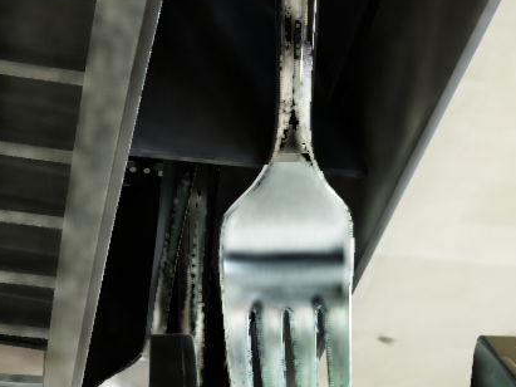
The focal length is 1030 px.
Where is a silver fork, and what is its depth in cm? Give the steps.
Pixel: (284, 251)
Edge pixels: (218, 241), (353, 241)
Apparent size = 353 - 218 = 135 px
Physical size ≈ 2.7 cm
Distance = focal length × physical size / apparent size = 1030 × 2.7 / 135 = 20.6 cm
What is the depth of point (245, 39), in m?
0.219
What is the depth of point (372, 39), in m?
0.197
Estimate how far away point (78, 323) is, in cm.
22.8
